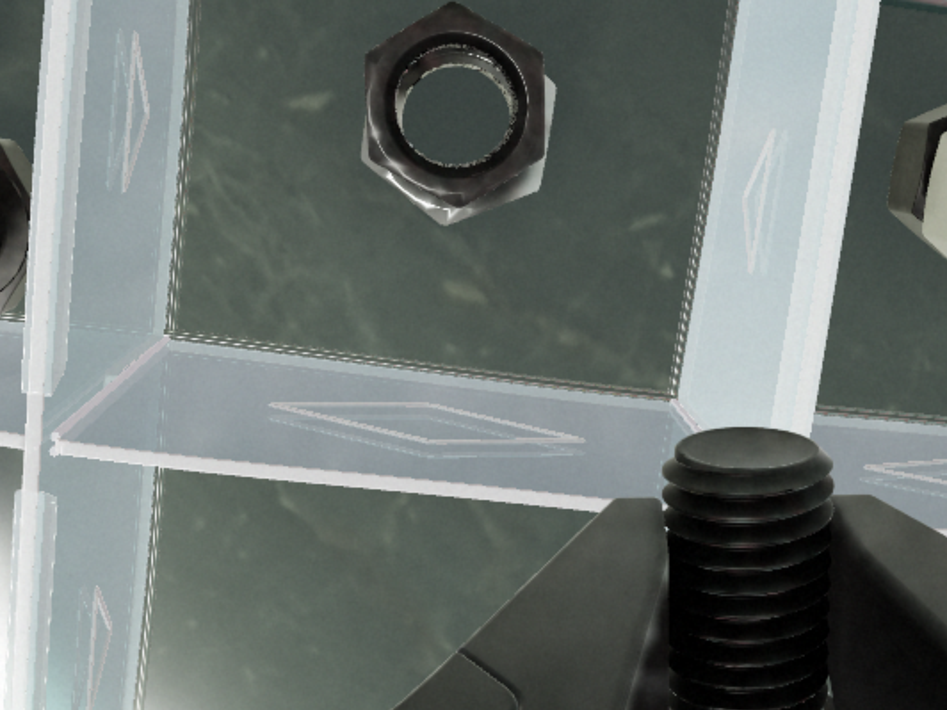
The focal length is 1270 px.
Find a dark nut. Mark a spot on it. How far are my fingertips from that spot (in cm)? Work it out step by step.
Where the fingertips would meet: pixel (723, 556), depth ≈ 10.8 cm
Dark nut: pixel (388, 146), depth ≈ 14.7 cm
Forward = object depth − fingertip depth = 14.7 − 10.8 = 3.9 cm
Right of the fingertips ≈ -3.5 cm
Down from the fingertips ≈ -4.2 cm
Distance = √(forward² + right² + down²) = √(3.9² + (-3.5)² + (-4.2)²) = 6.7 cm
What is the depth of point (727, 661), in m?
0.098
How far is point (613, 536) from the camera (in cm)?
9.4
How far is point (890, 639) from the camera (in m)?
0.084
